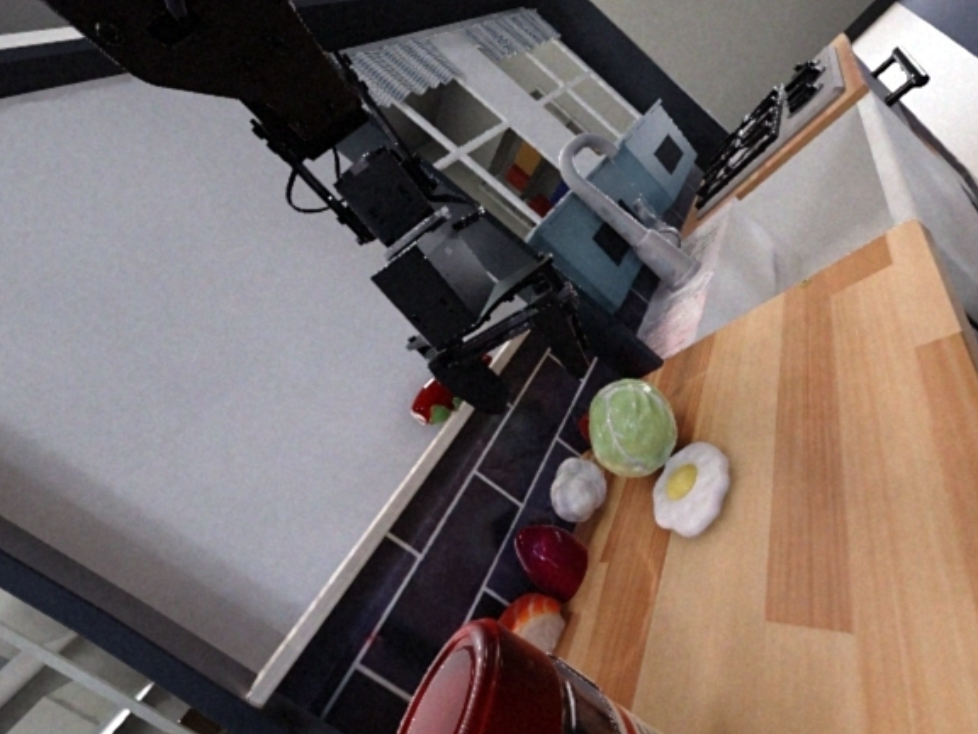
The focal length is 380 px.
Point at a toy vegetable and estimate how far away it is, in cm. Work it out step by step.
Position in the image: (547, 570)
Edge pixels: (519, 531), (582, 583)
Size in pixels = √((582 − 519)² + (583 − 531)²) = 82 px
Real size ≈ 5.1 cm
Distance = focal length × real size ÷ size in pixels = 380 × 5.1 ÷ 82 = 23.6 cm
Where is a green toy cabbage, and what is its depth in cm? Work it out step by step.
Position in the image: (632, 410)
Edge pixels: (621, 385), (644, 475)
Size in pixels = √((644 − 621)² + (475 − 385)²) = 93 px
Real size ≈ 5.9 cm
Distance = focal length × real size ÷ size in pixels = 380 × 5.9 ÷ 93 = 24.1 cm
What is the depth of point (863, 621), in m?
0.12
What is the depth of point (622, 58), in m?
0.75
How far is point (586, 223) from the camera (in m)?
0.47
